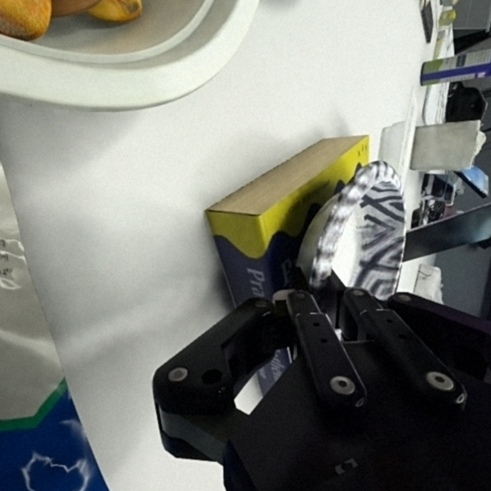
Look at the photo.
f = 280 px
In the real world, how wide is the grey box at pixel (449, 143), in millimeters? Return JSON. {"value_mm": 112}
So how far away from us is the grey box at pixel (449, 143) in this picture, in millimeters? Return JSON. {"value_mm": 679}
